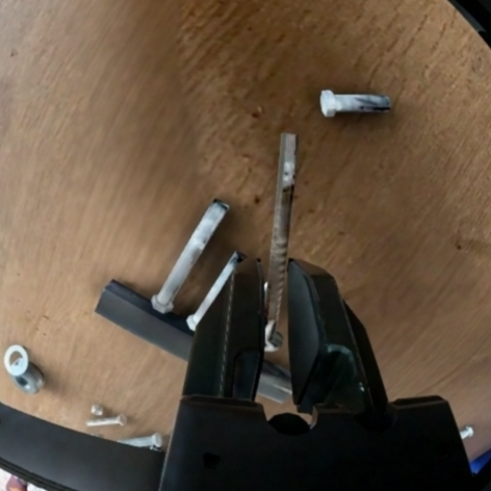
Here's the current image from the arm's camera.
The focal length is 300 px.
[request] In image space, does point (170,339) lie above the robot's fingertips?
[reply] no
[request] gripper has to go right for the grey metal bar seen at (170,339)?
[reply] no
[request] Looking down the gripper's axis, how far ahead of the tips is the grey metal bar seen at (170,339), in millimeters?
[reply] 7 millimeters
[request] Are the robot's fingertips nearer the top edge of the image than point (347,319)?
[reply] yes
